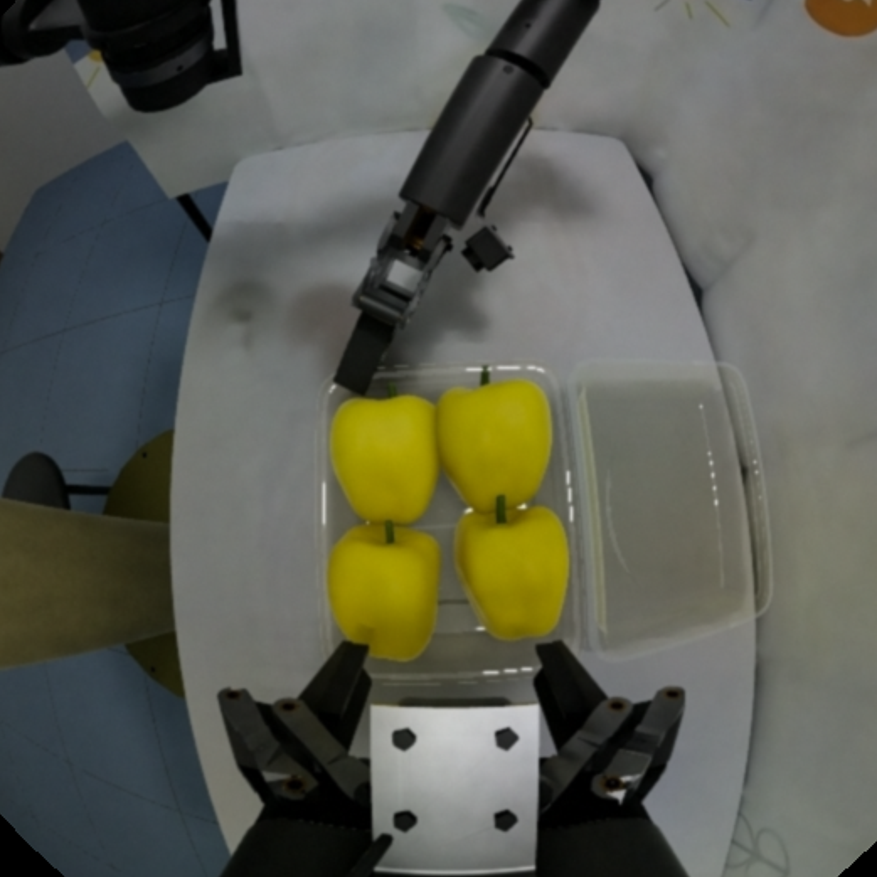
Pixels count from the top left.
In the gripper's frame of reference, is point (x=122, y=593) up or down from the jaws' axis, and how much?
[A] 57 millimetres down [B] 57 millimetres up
A
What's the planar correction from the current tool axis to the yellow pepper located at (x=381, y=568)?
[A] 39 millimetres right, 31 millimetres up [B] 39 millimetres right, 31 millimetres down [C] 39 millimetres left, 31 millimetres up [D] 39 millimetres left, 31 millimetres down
C
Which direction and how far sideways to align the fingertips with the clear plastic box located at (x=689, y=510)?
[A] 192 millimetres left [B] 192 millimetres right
B
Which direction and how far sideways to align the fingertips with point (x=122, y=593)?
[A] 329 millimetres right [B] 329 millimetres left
B
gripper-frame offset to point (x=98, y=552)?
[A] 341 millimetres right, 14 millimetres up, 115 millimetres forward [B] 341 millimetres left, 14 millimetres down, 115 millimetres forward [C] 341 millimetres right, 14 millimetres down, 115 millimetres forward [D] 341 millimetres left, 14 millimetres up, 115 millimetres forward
B
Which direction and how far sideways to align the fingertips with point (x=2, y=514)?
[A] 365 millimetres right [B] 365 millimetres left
B
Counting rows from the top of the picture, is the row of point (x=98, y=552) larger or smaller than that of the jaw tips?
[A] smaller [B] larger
A
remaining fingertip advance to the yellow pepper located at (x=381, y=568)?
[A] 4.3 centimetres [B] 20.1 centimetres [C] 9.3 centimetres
A
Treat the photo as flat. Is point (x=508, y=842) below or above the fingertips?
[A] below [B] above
A
